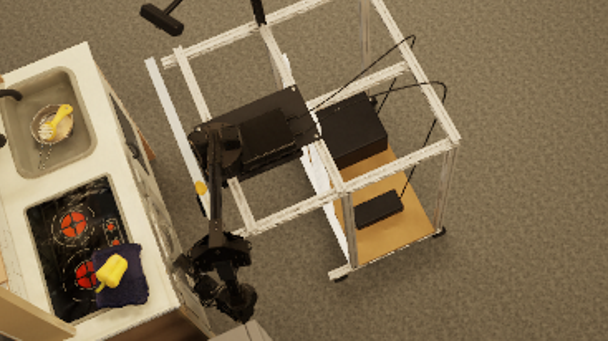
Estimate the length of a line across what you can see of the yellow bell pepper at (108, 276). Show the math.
True span ≈ 6.8 cm
Edge pixels: (99, 286), (125, 260)
Span in the image = sqrt((125 - 99)^2 + (286 - 260)^2) = 37 px
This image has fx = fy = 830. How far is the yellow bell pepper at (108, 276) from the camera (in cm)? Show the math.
Depth = focal length * true span / span in the image = 830 * 6.8 / 37 = 152.5 cm
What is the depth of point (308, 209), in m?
1.679
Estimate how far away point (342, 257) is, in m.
2.325
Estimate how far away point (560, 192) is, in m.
2.351
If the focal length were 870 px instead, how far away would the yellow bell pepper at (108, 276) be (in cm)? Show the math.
Depth = focal length * true span / span in the image = 870 * 6.8 / 37 = 159.9 cm
